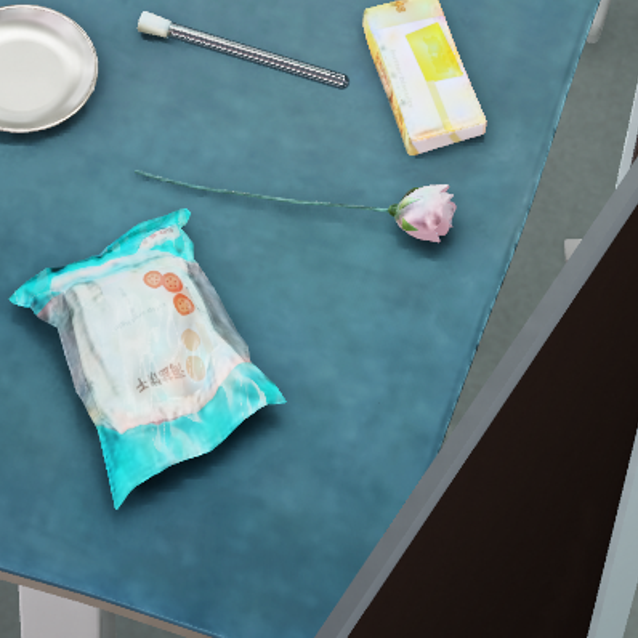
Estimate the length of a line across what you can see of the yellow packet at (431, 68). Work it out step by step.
True span: about 7.3 cm
Edge pixels: (383, 86), (459, 58)
Apparent span = sqrt((459 - 383)^2 + (86 - 58)^2) = 81 px
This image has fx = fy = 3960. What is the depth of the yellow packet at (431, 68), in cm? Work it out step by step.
Depth = focal length * true span / apparent span = 3960 * 7.3 / 81 = 356.9 cm
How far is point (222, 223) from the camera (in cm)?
345.5
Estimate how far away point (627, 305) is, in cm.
249.4
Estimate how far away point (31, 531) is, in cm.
327.7
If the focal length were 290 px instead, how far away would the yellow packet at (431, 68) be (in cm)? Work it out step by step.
Depth = focal length * true span / apparent span = 290 * 7.3 / 81 = 26.1 cm
